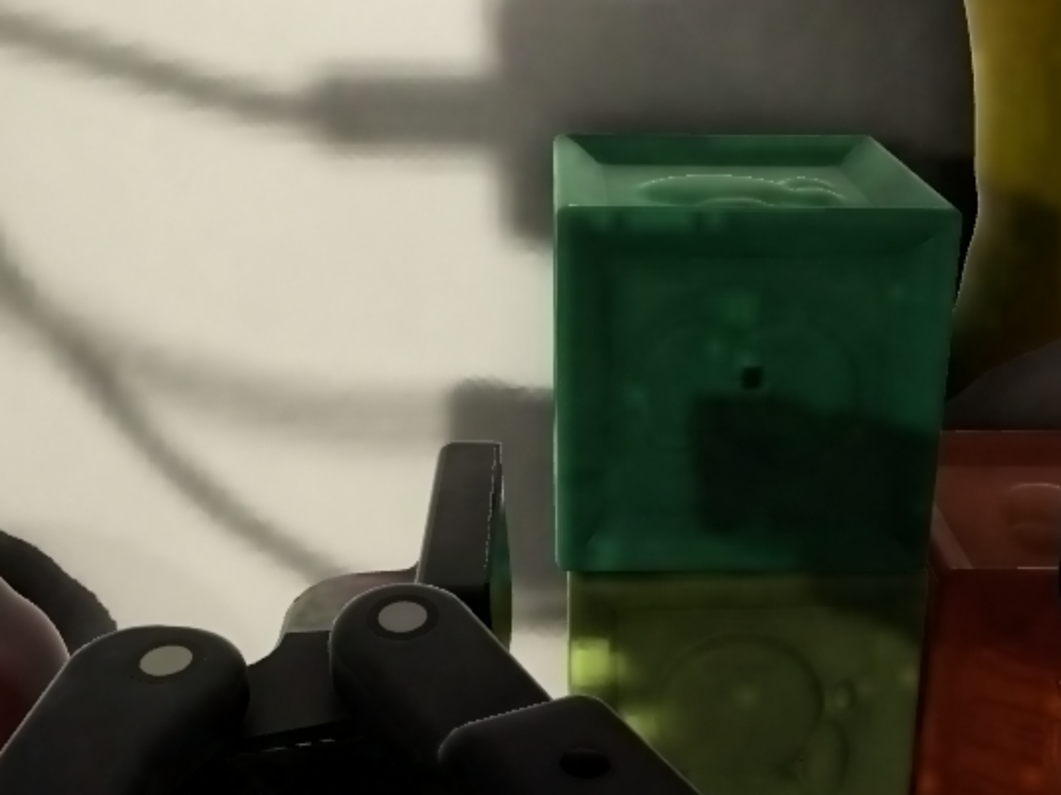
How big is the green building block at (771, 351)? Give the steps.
Physical span ~ 5.4 cm
Opposite edges: (553, 351), (949, 351)
Apparent span = 949 - 553 = 396 px
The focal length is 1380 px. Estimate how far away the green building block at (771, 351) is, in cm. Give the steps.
Depth = focal length * physical span / apparent span = 1380 * 5.4 / 396 = 18.8 cm
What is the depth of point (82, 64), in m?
0.226
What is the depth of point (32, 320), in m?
0.241
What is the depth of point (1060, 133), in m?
0.201
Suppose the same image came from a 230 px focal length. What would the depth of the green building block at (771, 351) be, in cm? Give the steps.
Depth = focal length * physical span / apparent span = 230 * 5.4 / 396 = 3.1 cm
